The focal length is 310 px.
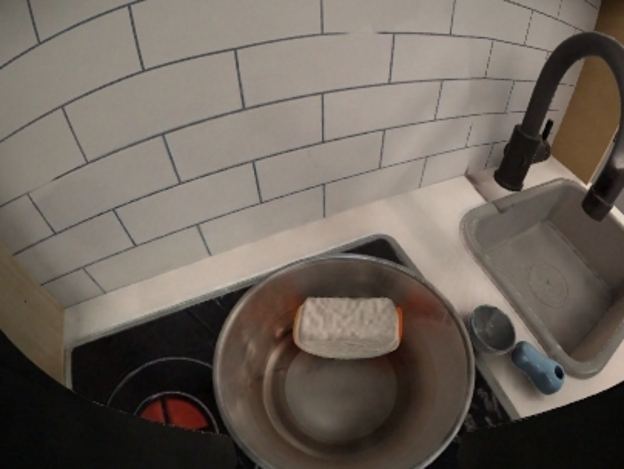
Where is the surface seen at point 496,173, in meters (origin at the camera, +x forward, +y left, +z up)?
(0.297, -0.203, 0.070)

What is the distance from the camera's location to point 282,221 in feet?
0.813

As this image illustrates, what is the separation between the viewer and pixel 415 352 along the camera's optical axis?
16.7cm

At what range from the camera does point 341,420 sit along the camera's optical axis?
0.490 ft

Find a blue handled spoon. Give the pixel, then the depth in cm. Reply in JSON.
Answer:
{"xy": [481, 327], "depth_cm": 18.5}

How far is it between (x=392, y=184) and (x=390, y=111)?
0.075m

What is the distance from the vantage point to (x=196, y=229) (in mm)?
217

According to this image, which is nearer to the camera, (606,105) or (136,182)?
(136,182)

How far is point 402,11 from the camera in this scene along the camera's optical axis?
155mm

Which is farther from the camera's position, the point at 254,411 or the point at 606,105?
the point at 606,105

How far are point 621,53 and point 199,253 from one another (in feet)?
1.129

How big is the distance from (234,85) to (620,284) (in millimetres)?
454

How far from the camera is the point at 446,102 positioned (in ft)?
0.729

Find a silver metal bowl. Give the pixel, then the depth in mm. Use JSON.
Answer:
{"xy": [419, 415], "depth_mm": 140}

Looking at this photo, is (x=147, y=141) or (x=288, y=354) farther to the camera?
(x=288, y=354)

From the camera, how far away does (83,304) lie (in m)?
0.210

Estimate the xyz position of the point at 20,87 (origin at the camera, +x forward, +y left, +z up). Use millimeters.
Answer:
(98, 152, 78)

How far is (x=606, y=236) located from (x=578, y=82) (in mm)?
201

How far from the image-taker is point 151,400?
158mm
